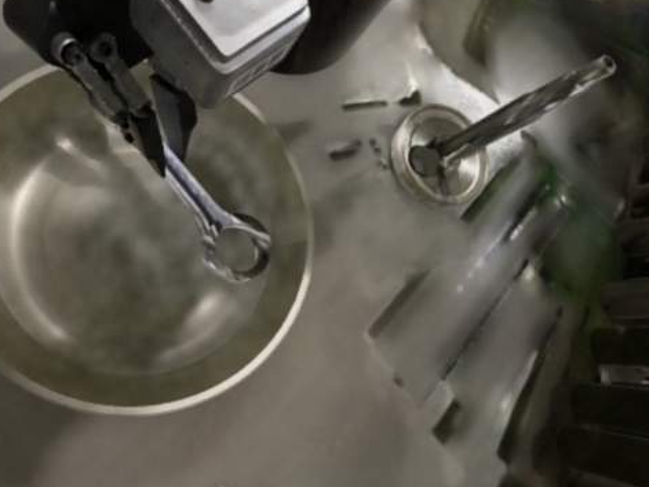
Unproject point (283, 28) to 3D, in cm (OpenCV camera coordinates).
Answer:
(-1.4, -6.6, 13.7)

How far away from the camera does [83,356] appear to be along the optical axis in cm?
25.3

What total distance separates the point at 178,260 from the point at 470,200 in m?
0.263

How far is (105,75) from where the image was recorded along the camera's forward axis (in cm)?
16.7

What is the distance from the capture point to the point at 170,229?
0.299 metres

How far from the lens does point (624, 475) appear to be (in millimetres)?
377

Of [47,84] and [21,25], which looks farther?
[47,84]

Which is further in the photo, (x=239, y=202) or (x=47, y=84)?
(x=239, y=202)

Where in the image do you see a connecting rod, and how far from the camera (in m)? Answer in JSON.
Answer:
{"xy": [200, 209], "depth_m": 0.260}

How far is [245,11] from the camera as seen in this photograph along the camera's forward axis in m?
0.127

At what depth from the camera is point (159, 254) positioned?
11.50 inches

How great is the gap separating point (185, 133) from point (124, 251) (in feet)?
0.328

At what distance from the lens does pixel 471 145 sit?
1.257ft

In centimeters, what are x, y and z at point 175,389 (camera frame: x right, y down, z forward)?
(-9.3, 9.0, 25.5)

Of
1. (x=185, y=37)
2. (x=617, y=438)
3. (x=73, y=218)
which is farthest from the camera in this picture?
(x=617, y=438)

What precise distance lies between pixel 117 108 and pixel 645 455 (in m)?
0.429

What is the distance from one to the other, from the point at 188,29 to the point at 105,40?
0.170ft

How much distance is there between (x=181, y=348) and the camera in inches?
11.24
